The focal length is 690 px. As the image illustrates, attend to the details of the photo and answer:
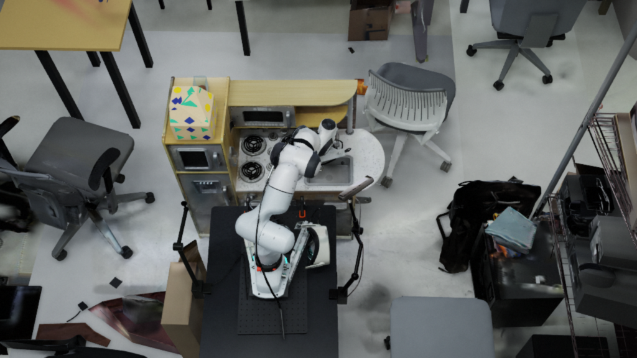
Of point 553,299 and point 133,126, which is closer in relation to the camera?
point 553,299

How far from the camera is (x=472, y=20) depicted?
4.853 meters

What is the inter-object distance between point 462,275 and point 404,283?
335 mm

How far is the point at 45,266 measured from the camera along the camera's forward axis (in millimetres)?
3945

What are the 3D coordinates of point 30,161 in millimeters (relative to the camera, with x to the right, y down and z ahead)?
(-1546, -92, 3686)

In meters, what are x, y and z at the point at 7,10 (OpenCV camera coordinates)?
(-1.677, -0.912, 3.712)

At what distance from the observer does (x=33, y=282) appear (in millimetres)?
3897

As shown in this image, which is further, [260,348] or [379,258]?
[379,258]

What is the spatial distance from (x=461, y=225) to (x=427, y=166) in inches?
24.43

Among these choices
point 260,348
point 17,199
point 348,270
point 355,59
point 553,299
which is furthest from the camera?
point 355,59

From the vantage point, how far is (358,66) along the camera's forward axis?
4.657 metres

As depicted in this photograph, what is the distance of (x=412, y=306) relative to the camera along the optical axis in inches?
128.61

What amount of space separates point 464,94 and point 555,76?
2.076 feet

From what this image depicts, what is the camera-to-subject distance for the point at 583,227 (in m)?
3.070

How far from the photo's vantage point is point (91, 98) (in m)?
4.562

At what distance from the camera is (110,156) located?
11.258 feet

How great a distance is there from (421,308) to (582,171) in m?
1.112
